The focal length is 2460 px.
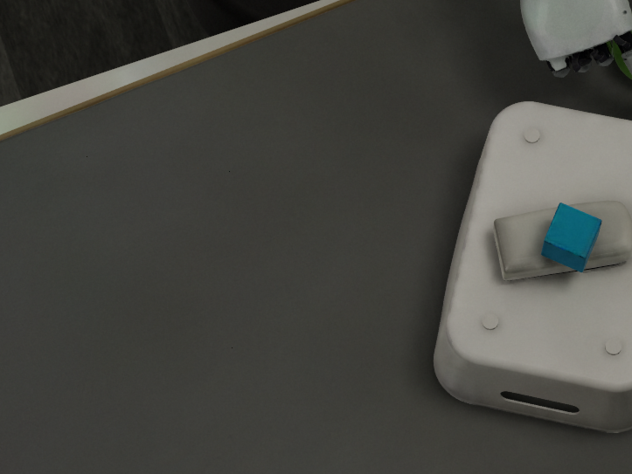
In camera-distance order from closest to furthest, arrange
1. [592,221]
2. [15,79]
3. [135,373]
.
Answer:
[592,221] < [135,373] < [15,79]

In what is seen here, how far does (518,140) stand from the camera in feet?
7.220

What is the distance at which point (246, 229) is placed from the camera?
2.278 m

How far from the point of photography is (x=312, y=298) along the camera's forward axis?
2.247 metres

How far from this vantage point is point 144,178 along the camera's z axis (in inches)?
90.68

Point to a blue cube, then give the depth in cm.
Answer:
[562, 237], 208.4 cm

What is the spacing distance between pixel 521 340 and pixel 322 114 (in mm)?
334

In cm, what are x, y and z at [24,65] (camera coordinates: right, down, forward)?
(-38.5, -22.8, 324.7)

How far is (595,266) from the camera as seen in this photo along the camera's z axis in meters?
2.139

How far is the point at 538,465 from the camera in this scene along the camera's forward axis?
217.4cm

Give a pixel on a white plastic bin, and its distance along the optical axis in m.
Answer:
[604, 349], 2.117 m

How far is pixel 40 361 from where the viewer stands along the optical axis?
2233 mm

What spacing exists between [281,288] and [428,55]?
276 millimetres

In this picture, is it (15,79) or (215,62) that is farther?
(15,79)

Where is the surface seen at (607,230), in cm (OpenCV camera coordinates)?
(25.3, -0.5, 212.7)

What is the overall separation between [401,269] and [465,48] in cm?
23.7

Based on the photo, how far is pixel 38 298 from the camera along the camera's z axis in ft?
7.410

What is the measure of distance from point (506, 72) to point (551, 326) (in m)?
0.312
